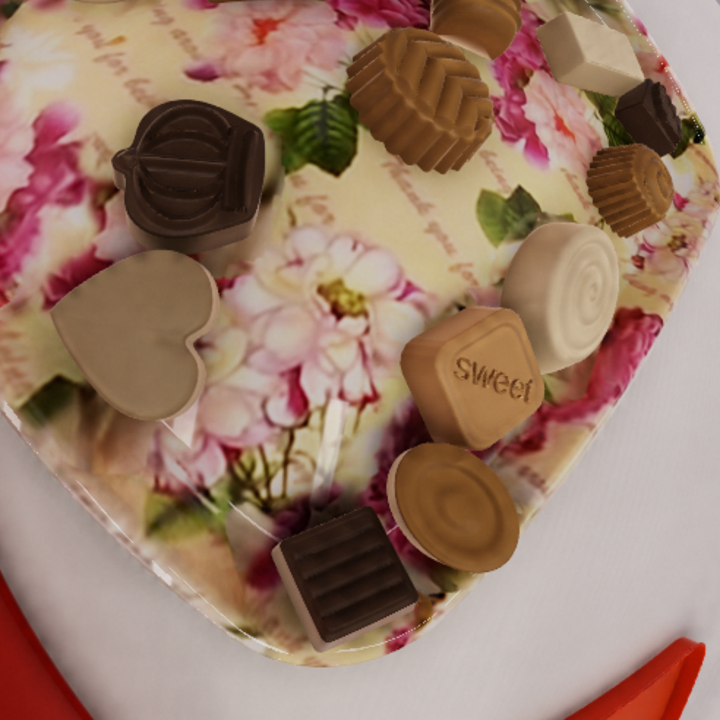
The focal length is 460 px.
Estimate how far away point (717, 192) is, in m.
0.119
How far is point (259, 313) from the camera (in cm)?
8.3
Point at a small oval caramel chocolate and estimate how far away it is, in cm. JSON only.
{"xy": [426, 504], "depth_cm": 7.4}
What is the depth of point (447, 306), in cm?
9.6
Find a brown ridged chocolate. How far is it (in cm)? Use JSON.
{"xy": [401, 106], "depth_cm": 7.9}
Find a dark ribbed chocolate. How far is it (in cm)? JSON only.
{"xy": [332, 606], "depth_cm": 6.5}
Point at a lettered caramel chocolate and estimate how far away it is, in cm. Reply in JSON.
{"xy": [444, 372], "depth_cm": 8.1}
